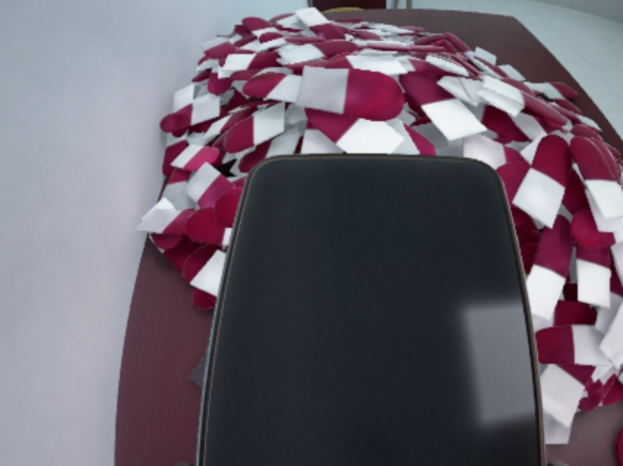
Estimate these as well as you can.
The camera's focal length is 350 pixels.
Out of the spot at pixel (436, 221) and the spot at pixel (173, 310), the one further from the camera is the spot at pixel (173, 310).
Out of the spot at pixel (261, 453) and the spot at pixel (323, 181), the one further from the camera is the spot at pixel (323, 181).
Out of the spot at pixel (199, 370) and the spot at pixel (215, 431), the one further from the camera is the spot at pixel (199, 370).
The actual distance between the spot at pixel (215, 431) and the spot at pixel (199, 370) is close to 112 mm.
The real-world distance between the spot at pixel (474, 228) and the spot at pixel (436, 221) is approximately 11 mm.
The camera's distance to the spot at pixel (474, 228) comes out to 87 mm.
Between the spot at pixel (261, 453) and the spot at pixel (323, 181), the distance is 74 mm.
